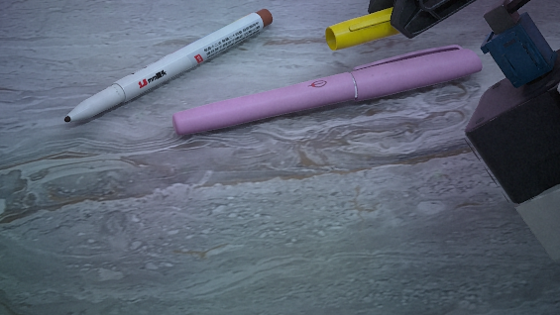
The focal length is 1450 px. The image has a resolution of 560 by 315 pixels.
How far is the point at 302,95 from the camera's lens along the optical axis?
0.621 m

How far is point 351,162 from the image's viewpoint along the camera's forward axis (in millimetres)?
589

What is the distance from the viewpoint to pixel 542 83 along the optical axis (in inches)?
14.78

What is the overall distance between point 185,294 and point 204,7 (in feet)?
0.849

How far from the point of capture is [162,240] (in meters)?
0.546

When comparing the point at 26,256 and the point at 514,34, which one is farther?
the point at 26,256

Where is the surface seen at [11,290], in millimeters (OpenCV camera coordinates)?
(-97, 48, 523)

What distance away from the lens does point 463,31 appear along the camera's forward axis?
2.275 ft

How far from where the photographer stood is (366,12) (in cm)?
72.1

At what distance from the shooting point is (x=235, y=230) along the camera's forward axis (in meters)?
0.549

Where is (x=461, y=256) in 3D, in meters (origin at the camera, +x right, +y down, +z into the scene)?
(0.065, 0.035, 0.523)

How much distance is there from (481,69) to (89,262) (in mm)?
206

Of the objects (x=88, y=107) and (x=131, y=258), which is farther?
(x=88, y=107)

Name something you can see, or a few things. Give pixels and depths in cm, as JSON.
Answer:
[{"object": "white pen", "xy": [145, 82], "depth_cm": 65.1}, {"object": "pink pen cap", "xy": [393, 71], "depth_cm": 63.0}, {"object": "yellow pen cap", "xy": [351, 31], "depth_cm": 62.6}]

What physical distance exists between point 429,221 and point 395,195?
2.3 cm

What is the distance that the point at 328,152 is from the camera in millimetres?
598

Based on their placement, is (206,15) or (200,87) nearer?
(200,87)

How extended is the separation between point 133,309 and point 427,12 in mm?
209
